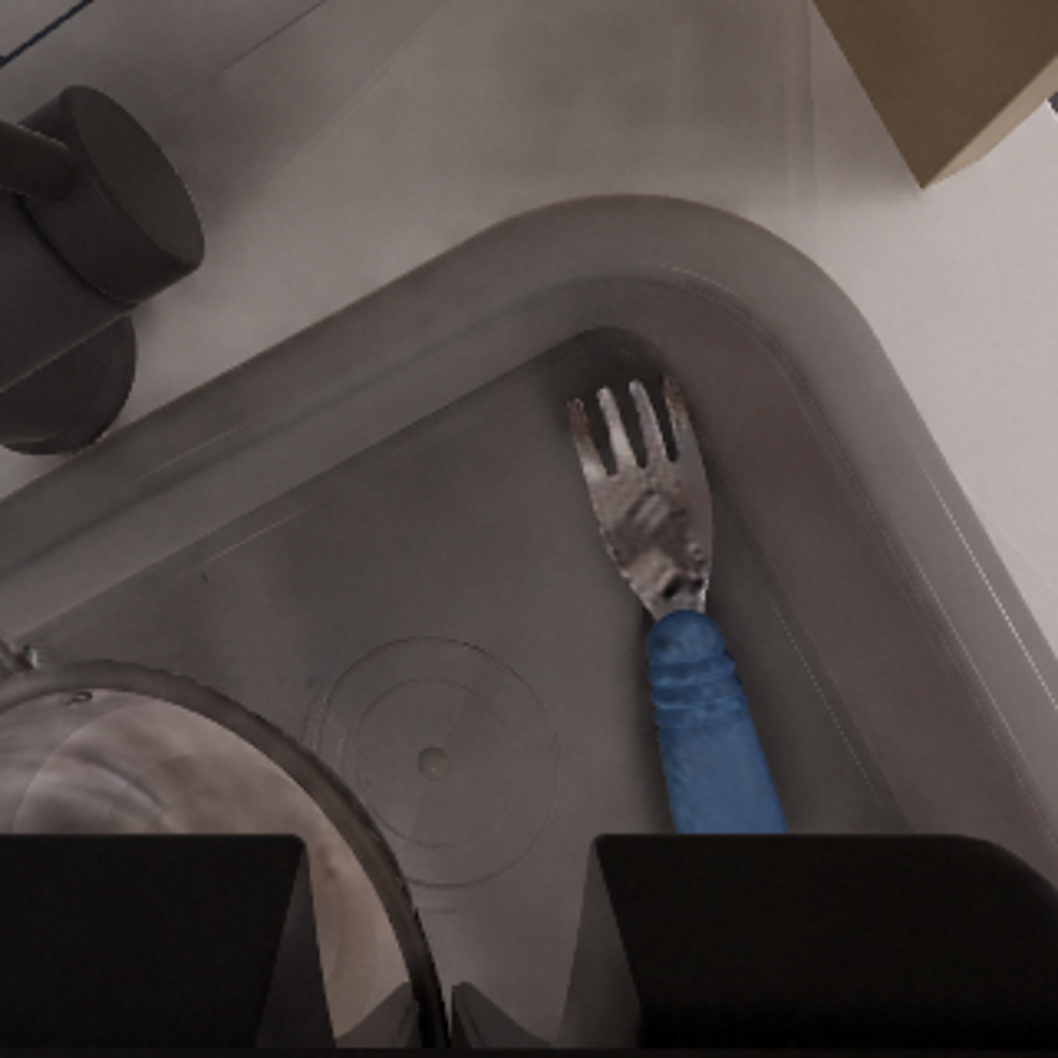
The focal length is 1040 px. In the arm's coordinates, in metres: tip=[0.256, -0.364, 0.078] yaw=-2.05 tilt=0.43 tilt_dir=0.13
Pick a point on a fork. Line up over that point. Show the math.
Fork: at (667, 571)
Going straight down, the gripper lands at: (537, 781)
Offset right in the image ≈ 0.029 m
Offset up in the image ≈ 0.049 m
Image right, in the arm's axes = (cos(yaw), sin(yaw)) = (cos(-2.05), sin(-2.05)) = (-0.461, -0.887)
Image up, in the arm's axes = (-sin(yaw), cos(yaw)) = (0.887, -0.461)
Move = offset right × image right + offset up × image up = 0.029 × (-0.461, -0.887) + 0.049 × (0.887, -0.461) = (0.030, -0.048) m
Goal = tip + move = (0.256, -0.364) + (0.030, -0.048) = (0.286, -0.412) m
Distance to move = √(0.030² + (-0.048)²) = 0.057 m
Lined up to begin with (within 0.02 m)? 0.057 ≥ 0.02, so no
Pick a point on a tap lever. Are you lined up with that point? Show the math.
Tap lever: at (87, 186)
Going straight down, the gripper lands at: (537, 781)
Offset right in the image ≈ -0.038 m
Offset up in the image ≈ 0.111 m
Image right, in the arm's axes = (cos(yaw), sin(yaw)) = (cos(-2.05), sin(-2.05)) = (-0.461, -0.887)
Image up, in the arm's axes = (-sin(yaw), cos(yaw)) = (0.887, -0.461)
Move = offset right × image right + offset up × image up = -0.038 × (-0.461, -0.887) + 0.111 × (0.887, -0.461) = (0.116, -0.017) m
Goal = tip + move = (0.256, -0.364) + (0.116, -0.017) = (0.372, -0.381) m
Distance to move = √(0.116² + (-0.017)²) = 0.117 m
Lined up (within 0.02 m)? 0.117 ≥ 0.02, so no
